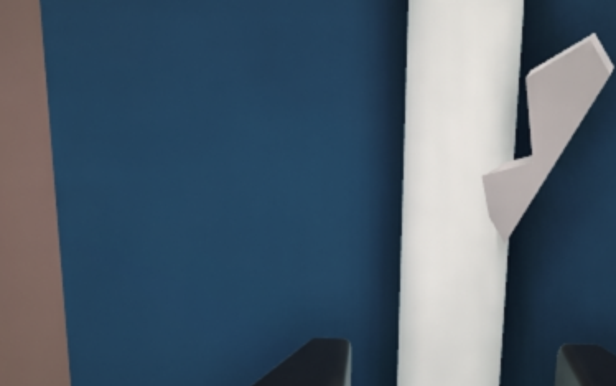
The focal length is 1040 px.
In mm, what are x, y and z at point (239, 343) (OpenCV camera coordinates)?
(-8, 18, 124)

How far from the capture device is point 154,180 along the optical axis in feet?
0.39

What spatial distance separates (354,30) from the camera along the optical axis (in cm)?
11.0

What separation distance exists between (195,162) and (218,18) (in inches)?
0.64

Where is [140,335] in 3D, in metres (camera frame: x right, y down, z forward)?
(-0.020, 0.017, 0.124)

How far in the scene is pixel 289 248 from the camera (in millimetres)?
119

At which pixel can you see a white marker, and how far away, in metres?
[445, 38], 0.098 metres

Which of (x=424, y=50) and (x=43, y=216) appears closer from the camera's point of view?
(x=424, y=50)

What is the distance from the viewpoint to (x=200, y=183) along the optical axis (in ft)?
0.39

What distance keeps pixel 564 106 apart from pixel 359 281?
3.5cm

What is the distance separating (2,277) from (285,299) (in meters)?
0.03

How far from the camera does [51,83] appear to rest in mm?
115

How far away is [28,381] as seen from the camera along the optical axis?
0.423ft

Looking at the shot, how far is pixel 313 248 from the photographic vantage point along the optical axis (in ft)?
0.39

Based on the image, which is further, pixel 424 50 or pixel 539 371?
pixel 539 371

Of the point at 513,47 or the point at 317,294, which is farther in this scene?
the point at 317,294

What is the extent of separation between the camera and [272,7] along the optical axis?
110 mm

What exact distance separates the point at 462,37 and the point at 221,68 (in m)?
0.03
